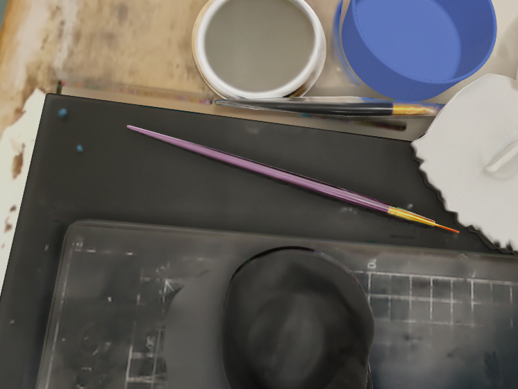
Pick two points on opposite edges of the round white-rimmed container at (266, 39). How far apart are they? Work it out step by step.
Real size ≈ 7.2 cm
Edge pixels: (191, 42), (324, 38)
Apparent size = √((324 − 191)² + (42 − 38)²) = 133 px
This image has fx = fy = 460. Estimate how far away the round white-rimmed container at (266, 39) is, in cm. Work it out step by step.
Depth = focal length × real size / apparent size = 460 × 7.2 / 133 = 24.9 cm
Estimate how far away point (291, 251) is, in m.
0.195
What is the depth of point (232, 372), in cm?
17.7
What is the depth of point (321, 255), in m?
0.197
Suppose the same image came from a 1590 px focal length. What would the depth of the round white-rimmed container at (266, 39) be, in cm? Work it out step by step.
Depth = focal length × real size / apparent size = 1590 × 7.2 / 133 = 86.1 cm
